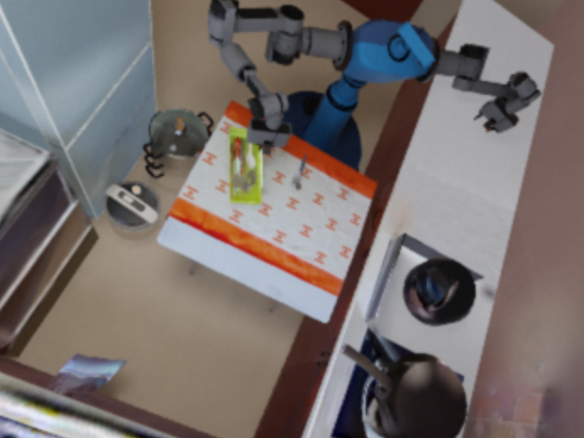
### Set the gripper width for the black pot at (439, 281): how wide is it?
26 cm

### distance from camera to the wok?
133 cm

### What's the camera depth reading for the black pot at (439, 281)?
152 cm

